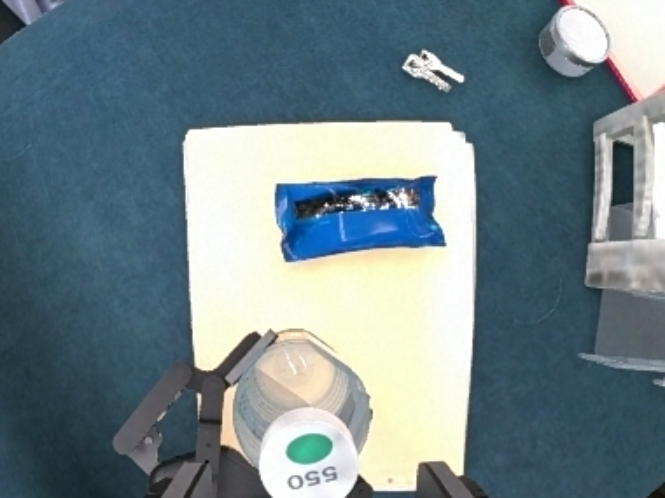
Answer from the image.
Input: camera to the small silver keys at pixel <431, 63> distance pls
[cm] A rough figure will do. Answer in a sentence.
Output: The camera is separated from the small silver keys at pixel <431, 63> by 37 centimetres.
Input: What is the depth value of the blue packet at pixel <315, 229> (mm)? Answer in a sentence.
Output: Looking through the camera, the blue packet at pixel <315, 229> is about 353 millimetres away.
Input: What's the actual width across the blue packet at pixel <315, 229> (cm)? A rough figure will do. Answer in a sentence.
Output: Width-wise, the blue packet at pixel <315, 229> comes in at 5 centimetres.
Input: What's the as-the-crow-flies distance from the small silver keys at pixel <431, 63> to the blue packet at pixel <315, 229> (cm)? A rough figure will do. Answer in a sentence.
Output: A straight line from the small silver keys at pixel <431, 63> to the blue packet at pixel <315, 229> would be 18 centimetres long.
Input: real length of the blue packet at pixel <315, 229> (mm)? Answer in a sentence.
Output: Along its longest axis, the blue packet at pixel <315, 229> measures 123 millimetres.
